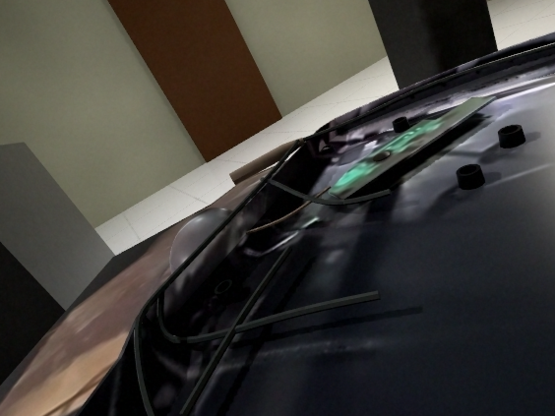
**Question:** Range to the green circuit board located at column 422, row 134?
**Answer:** The green circuit board located at column 422, row 134 sits about 213 millimetres away.

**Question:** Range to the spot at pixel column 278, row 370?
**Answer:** The spot at pixel column 278, row 370 sits about 127 millimetres away.

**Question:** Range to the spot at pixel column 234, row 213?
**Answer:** The spot at pixel column 234, row 213 sits about 208 millimetres away.

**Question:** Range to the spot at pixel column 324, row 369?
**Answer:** The spot at pixel column 324, row 369 sits about 119 millimetres away.

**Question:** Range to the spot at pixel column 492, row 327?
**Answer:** The spot at pixel column 492, row 327 sits about 104 millimetres away.

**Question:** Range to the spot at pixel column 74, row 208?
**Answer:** The spot at pixel column 74, row 208 sits about 1460 millimetres away.

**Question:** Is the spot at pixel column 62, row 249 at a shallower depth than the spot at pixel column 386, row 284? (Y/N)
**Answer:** N

